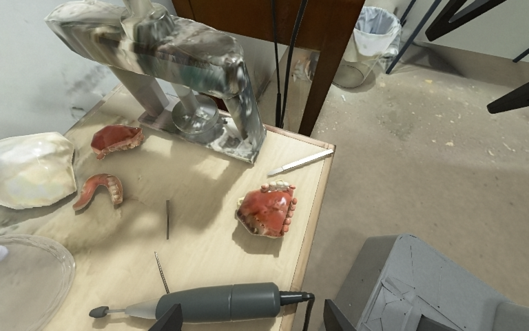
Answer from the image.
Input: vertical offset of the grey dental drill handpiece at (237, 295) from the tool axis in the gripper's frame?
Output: Move the gripper 1.8 in down.
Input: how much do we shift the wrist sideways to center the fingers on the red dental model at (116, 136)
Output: 7.3 in left, approximately.
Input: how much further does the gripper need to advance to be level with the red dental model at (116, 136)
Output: Looks like 5.9 in.
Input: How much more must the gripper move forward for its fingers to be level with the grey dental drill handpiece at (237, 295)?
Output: Still 1.7 in.
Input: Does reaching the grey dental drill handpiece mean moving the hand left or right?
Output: The answer is left.
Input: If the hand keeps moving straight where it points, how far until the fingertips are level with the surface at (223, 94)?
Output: Around 3.0 in forward.
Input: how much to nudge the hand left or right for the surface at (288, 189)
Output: I'd say 1.3 in right.
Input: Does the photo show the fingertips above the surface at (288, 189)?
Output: No.
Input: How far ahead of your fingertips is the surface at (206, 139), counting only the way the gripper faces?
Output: 6.5 in along the approach axis.
